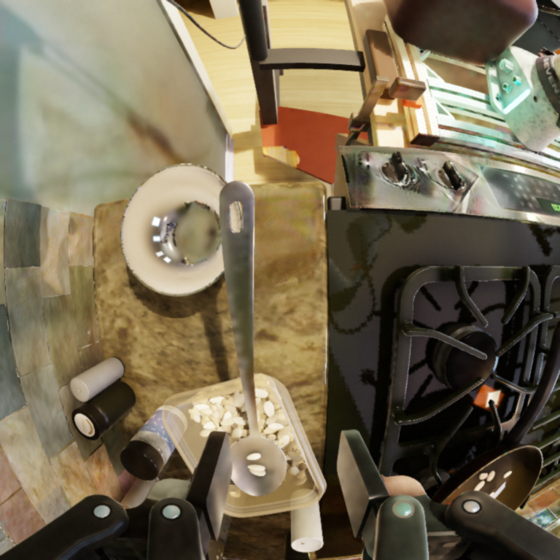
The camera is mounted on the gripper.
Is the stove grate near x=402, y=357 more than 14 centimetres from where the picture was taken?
Yes
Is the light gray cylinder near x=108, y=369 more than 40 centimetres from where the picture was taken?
No
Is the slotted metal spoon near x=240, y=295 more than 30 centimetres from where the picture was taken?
No
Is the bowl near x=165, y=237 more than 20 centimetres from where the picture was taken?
Yes
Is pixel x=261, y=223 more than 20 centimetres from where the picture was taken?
Yes
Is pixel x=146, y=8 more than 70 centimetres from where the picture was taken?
No
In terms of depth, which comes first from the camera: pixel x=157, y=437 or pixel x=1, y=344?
pixel x=1, y=344
